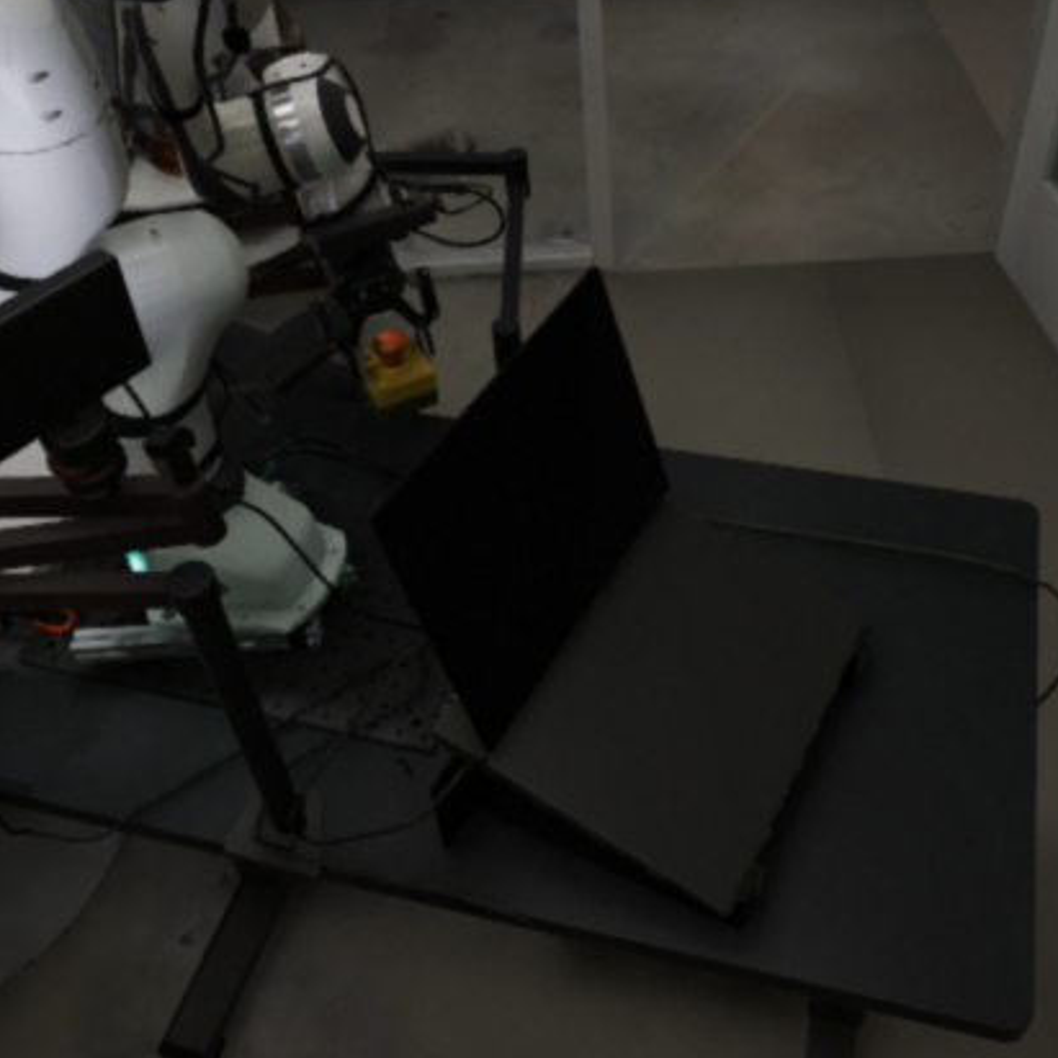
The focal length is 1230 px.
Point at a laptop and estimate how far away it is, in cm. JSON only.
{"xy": [593, 590], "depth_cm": 112.6}
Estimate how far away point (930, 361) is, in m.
2.731
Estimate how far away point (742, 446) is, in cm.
256.1
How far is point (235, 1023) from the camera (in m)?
1.746
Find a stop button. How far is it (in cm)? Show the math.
Location: (408, 379)
Edges: (376, 335), (414, 411)
Size in the image = sqrt((414 - 376)^2 + (411 - 335)^2) = 85 px
Actual size ≈ 9.8 cm
Distance from the camera = focal length * actual size / size in the image = 1230 * 9.8 / 85 = 141.8 cm
